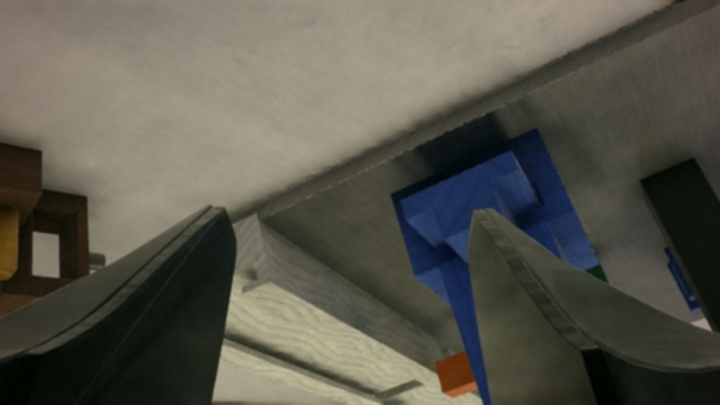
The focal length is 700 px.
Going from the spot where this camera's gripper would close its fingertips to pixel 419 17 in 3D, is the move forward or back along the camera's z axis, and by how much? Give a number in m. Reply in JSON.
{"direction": "forward", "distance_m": 0.063}

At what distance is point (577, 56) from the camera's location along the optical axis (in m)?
0.233

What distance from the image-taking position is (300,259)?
28.6cm

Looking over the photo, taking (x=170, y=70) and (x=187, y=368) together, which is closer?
(x=187, y=368)

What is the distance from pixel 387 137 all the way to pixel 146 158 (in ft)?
0.274

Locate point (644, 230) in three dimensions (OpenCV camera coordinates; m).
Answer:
(0.145, 0.014, 0.357)

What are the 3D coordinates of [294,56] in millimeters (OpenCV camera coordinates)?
(-20, -43, 208)

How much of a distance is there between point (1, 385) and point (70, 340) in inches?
0.40

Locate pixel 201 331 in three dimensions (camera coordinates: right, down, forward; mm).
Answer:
(-29, 23, 127)

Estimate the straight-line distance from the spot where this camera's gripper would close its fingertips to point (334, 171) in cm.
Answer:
11.6

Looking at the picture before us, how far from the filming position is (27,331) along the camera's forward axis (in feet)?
0.269

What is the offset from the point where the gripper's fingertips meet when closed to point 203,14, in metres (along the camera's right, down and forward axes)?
(-0.037, -0.050, 0.044)

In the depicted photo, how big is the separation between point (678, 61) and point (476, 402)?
0.299 m

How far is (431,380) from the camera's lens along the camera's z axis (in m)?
0.406

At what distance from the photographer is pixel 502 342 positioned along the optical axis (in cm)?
11.5

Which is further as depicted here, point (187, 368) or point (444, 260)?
point (444, 260)

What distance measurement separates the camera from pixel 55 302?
0.093 m

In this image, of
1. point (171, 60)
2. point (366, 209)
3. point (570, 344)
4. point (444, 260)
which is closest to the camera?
point (570, 344)

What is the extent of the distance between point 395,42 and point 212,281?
4.27 inches

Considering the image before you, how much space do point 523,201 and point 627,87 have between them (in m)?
0.055

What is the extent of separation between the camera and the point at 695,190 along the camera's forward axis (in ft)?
0.972

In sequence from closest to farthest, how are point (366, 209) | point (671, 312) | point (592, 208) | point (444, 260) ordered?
point (444, 260)
point (366, 209)
point (592, 208)
point (671, 312)

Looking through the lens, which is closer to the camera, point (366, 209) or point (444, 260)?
point (444, 260)

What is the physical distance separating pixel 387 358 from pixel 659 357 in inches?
11.69

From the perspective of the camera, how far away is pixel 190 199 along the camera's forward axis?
25.8 cm

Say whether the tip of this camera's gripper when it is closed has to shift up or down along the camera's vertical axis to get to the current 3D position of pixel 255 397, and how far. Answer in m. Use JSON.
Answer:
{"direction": "down", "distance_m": 0.131}

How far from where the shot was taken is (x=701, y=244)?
287 mm
